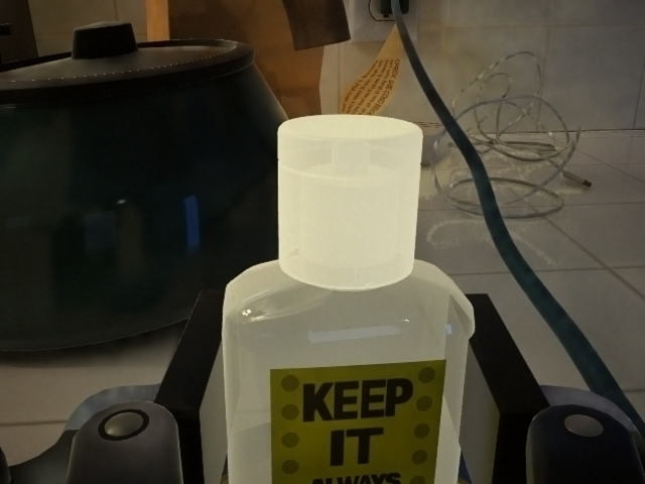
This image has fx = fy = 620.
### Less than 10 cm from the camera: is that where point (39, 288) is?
No

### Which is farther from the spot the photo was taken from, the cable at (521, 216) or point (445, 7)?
point (445, 7)

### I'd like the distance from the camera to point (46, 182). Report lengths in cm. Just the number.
24.4

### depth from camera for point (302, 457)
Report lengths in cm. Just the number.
10.0

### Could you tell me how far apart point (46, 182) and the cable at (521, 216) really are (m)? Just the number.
0.297

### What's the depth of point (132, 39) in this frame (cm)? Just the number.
31.8

